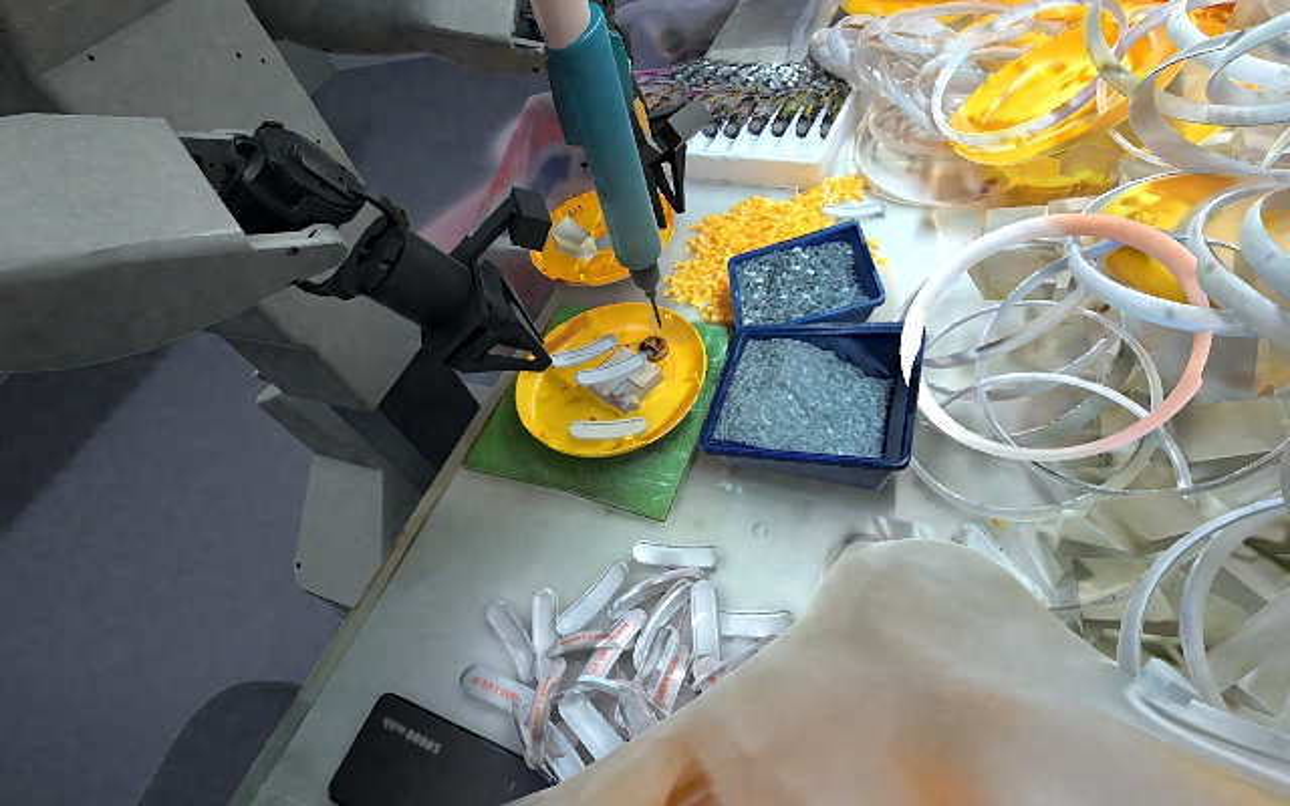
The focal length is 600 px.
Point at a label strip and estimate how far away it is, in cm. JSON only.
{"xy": [577, 619], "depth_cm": 47.5}
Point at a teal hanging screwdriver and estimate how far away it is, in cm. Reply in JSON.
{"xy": [587, 123], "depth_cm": 34.6}
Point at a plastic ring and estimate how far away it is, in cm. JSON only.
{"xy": [972, 254], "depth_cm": 47.4}
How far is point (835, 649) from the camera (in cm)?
28.7
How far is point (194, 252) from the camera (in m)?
0.304
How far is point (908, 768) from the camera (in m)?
0.207
